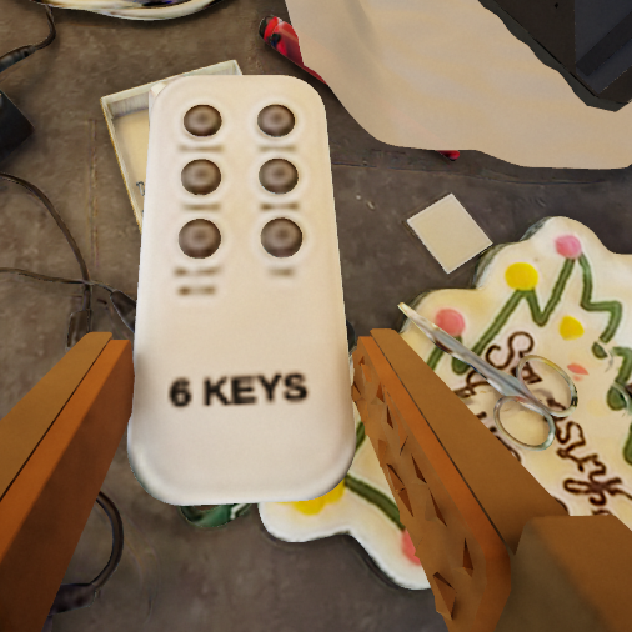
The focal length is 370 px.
Operator: If you measured from the camera, would the spot at pixel column 74, row 216 or the spot at pixel column 164, row 216 be closer?
Robot: spot at pixel column 164, row 216
Operator: ok so the spot at pixel column 94, row 246 and the white remote control seen at column 226, row 237, which one is further away from the camera in this shot
Robot: spot at pixel column 94, row 246
Operator: Looking at this photo, what's the depth of the spot at pixel column 531, row 354, in centimeters?
Robot: 20.3
Operator: please estimate depth for the spot at pixel column 570, row 511
[centimeters]
Robot: 19.4
Operator: Taking depth into account, what's the distance between the spot at pixel column 581, row 391 and the white remote control seen at column 226, row 237, in centimeters?
Robot: 20.2
Operator: What's the z-distance of the spot at pixel column 581, row 391 from the camera, in centimeters?
Robot: 20.6
Operator: Tell me how far it is between the spot at pixel column 164, row 216 and the spot at pixel column 94, row 246. [centimeters]
Robot: 14.8
